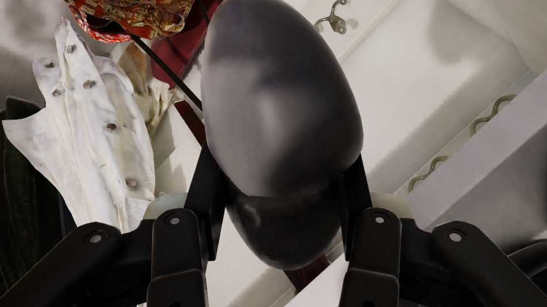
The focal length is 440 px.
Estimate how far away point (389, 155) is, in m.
0.567
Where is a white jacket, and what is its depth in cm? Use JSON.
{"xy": [90, 110], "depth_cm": 75.4}
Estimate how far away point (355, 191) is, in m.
0.130
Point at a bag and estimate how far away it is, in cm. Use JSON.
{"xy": [110, 34], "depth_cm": 82.6}
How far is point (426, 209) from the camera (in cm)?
20.9
